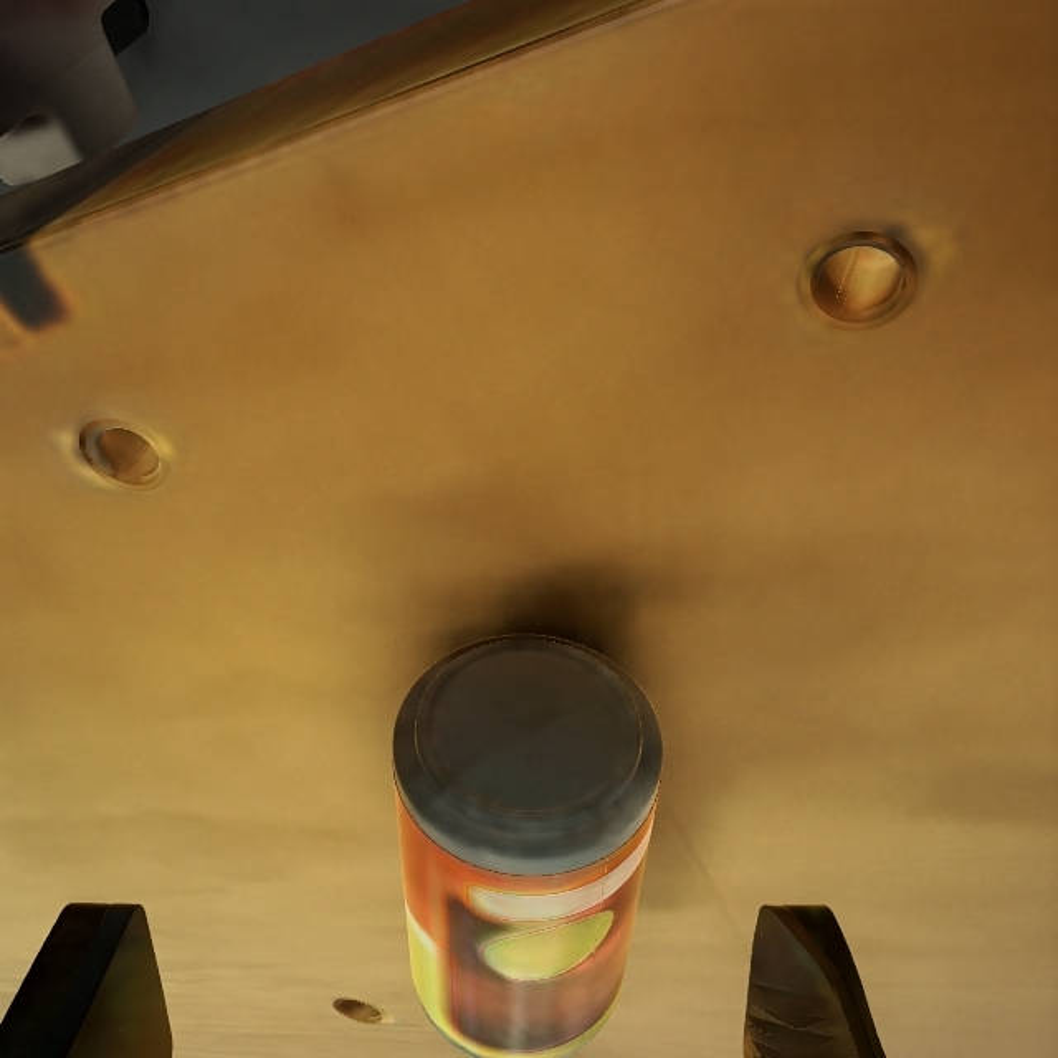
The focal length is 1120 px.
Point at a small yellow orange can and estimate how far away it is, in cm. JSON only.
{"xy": [562, 873], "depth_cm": 11.1}
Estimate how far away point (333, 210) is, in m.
0.097
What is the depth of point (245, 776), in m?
0.162
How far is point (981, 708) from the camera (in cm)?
12.2
